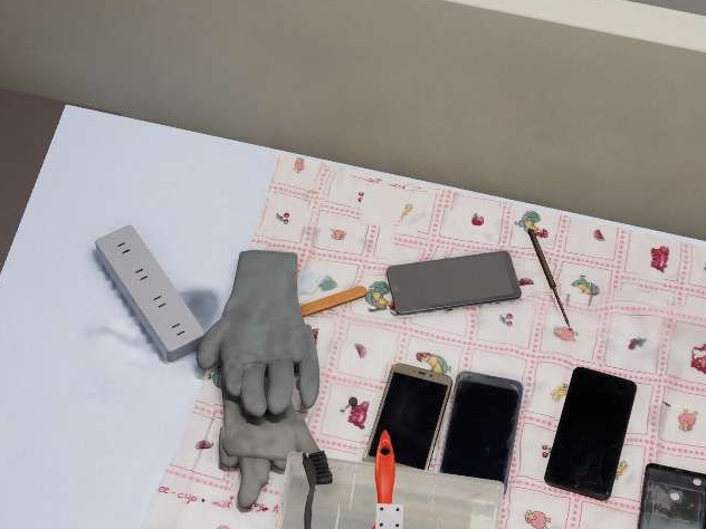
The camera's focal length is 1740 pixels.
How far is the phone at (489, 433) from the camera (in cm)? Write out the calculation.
Real span ≈ 7.9 cm
Edge pixels: (446, 425), (514, 438)
Span in the image = √((514 - 446)² + (438 - 425)²) = 69 px
Distance from the camera = focal length · real span / span in the image = 1740 · 7.9 / 69 = 199.2 cm
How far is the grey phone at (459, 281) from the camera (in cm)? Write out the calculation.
Real span ≈ 15.6 cm
Edge pixels: (391, 291), (515, 274)
Span in the image = √((515 - 391)² + (291 - 274)²) = 125 px
Distance from the camera = focal length · real span / span in the image = 1740 · 15.6 / 125 = 217.2 cm
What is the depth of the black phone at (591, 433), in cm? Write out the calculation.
Real span ≈ 7.7 cm
Edge pixels: (558, 424), (624, 442)
Span in the image = √((624 - 558)² + (442 - 424)²) = 68 px
Distance from the camera = focal length · real span / span in the image = 1740 · 7.7 / 68 = 197.0 cm
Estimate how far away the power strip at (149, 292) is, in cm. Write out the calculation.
Real span ≈ 5.5 cm
Edge pixels: (130, 305), (169, 280)
Span in the image = √((169 - 130)² + (305 - 280)²) = 46 px
Distance from the camera = focal length · real span / span in the image = 1740 · 5.5 / 46 = 208.0 cm
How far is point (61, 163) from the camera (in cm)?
224.5
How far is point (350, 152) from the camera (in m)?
2.240
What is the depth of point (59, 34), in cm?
220.1
